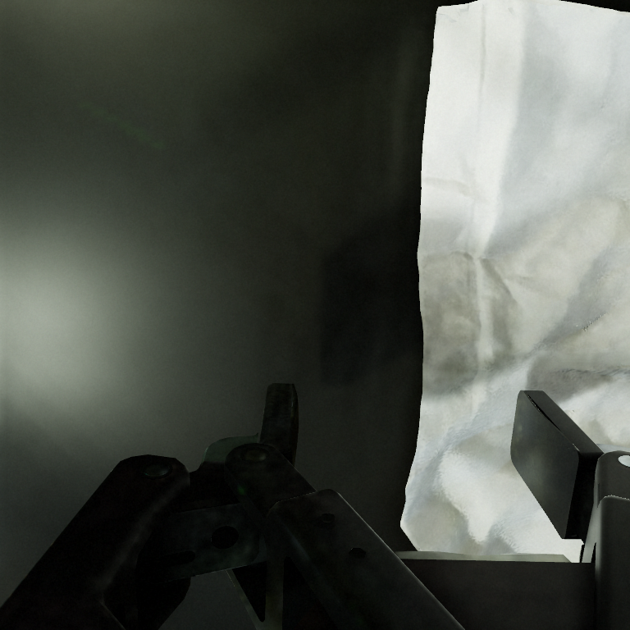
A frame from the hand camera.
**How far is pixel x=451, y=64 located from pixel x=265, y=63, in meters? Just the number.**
0.050

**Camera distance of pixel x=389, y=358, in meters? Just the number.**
0.190

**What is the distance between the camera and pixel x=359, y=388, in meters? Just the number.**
0.193

